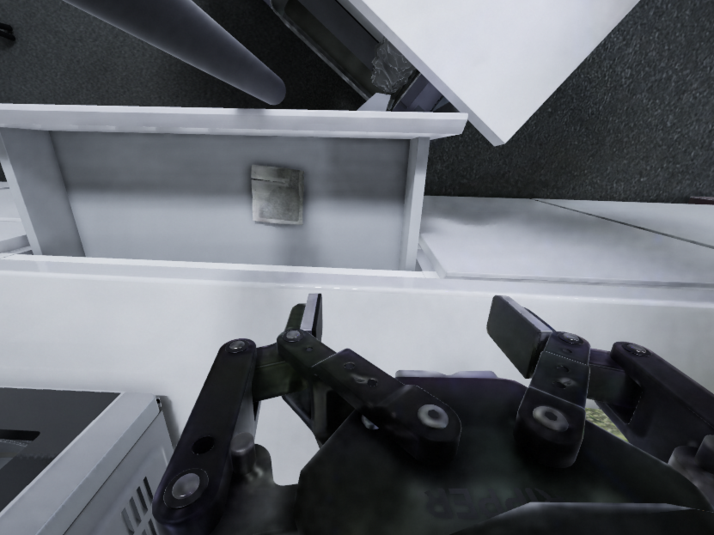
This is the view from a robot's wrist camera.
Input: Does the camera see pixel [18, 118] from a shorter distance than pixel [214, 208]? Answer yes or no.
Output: Yes.
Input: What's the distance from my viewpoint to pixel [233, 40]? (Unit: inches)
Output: About 8.9 inches.
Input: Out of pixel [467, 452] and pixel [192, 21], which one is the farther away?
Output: Pixel [192, 21].
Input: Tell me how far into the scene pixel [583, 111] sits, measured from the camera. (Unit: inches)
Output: About 41.0 inches.
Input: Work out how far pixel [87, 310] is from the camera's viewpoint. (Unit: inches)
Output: About 12.2 inches.
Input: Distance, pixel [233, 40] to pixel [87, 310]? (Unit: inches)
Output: About 11.9 inches.
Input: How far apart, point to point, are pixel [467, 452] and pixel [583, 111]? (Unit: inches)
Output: About 52.6 inches.
